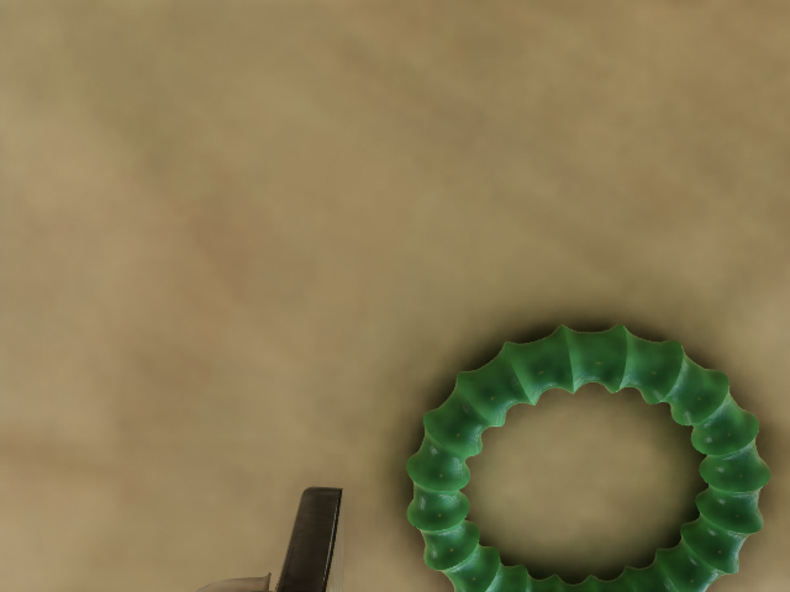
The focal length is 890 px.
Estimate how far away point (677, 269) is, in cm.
15.0
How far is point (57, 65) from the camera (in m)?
0.141
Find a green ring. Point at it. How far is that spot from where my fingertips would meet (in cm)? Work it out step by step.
Where the fingertips would meet: pixel (578, 513), depth ≈ 16.6 cm
Green ring: pixel (636, 359), depth ≈ 14.7 cm
Forward = object depth - fingertip depth = 14.7 - 16.6 = -1.9 cm
Right of the fingertips ≈ 0.6 cm
Down from the fingertips ≈ -3.0 cm
Total distance = sqrt(forward^2 + right^2 + down^2) = sqrt((-1.9)^2 + 0.6^2 + (-3.0)^2) = 3.6 cm
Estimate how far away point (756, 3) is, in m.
0.134
